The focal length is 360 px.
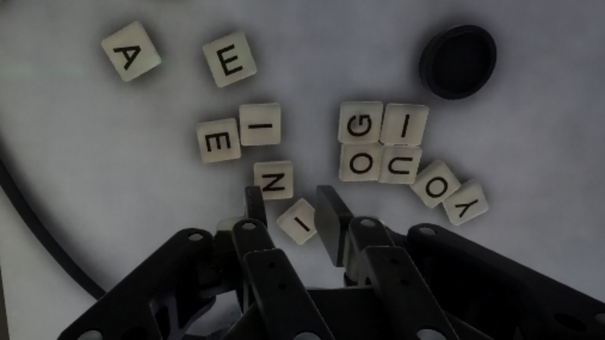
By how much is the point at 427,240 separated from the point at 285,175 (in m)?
0.074

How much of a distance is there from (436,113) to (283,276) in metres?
0.129

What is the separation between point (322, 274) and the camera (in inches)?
8.16

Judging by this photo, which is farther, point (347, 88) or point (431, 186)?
point (431, 186)

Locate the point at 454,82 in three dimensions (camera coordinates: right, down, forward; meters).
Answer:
(0.066, -0.039, 0.180)

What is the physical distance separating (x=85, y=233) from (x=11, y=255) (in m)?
0.043

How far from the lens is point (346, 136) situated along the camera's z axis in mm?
177

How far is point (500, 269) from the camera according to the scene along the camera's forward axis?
0.366ft

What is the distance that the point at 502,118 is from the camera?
196 mm

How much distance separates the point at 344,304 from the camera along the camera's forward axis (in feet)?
0.308

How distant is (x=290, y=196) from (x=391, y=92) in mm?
68

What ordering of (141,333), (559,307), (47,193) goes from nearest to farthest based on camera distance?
1. (141,333)
2. (559,307)
3. (47,193)

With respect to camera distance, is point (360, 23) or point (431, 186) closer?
point (360, 23)

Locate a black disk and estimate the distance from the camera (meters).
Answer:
(443, 65), 0.176 meters

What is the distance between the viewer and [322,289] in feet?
0.331

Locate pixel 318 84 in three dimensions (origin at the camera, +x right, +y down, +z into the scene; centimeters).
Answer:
(0.6, -3.9, 17.1)

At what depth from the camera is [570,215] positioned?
0.735 feet

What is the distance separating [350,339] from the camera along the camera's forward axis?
8.3 centimetres
